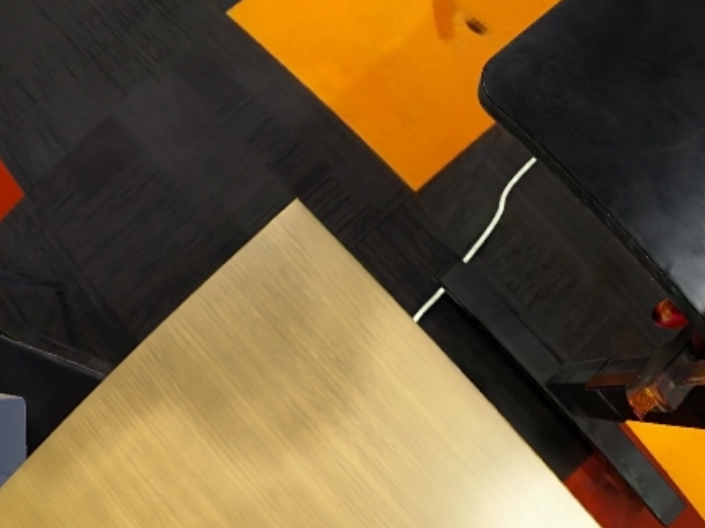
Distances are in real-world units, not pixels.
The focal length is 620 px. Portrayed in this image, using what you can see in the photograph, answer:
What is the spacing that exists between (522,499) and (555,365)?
658mm

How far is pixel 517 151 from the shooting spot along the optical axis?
1240mm

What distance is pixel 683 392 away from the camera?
0.31 m

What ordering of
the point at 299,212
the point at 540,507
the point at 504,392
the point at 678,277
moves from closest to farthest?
the point at 678,277 → the point at 540,507 → the point at 299,212 → the point at 504,392

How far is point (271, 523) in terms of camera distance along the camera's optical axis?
1.356 feet

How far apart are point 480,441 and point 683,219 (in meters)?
0.21

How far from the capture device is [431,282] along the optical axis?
3.909 ft

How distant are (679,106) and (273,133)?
103.9cm

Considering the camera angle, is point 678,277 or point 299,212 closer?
point 678,277

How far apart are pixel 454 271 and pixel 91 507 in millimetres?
770

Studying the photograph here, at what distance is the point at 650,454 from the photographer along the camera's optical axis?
110.1cm

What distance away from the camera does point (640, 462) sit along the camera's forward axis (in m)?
0.98

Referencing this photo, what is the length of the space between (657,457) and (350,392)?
949mm

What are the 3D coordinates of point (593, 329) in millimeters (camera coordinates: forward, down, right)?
(1159, 121, 475)

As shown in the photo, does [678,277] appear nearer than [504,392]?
Yes

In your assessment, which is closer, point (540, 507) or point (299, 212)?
point (540, 507)

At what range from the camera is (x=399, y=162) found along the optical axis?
1243 mm

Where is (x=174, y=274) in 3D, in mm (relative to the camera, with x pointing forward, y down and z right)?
(1218, 17, -357)

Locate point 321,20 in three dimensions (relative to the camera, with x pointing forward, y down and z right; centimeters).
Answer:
(132.3, -54.6, -6.6)

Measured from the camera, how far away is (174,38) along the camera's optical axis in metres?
1.33

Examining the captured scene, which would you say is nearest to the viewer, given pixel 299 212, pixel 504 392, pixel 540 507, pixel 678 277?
pixel 678 277

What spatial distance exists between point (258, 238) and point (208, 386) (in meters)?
0.11

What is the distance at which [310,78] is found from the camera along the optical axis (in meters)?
1.29
